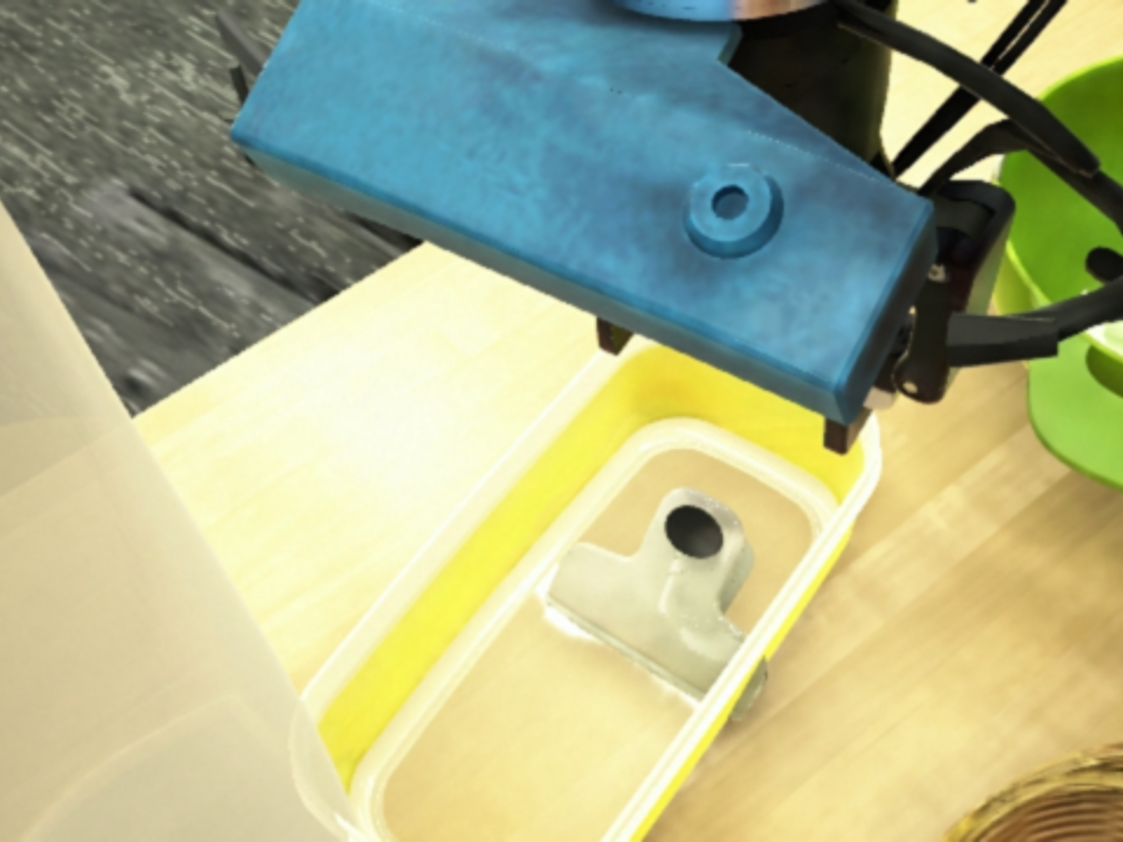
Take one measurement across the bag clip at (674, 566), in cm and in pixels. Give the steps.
Real span ≈ 6.9 cm
Edges: (620, 654), (715, 500)
Span in pixels = sqrt((715 - 620)^2 + (654 - 500)^2) = 181 px
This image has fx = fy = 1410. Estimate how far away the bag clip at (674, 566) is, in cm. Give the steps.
Distance from the camera = focal length * real span / span in pixels = 1410 * 6.9 / 181 = 53.8 cm
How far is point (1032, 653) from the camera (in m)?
0.532
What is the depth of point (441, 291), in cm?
65.8
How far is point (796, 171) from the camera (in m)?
0.240
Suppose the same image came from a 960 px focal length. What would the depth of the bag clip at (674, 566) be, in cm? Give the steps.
Distance from the camera = focal length * real span / span in pixels = 960 * 6.9 / 181 = 36.6 cm
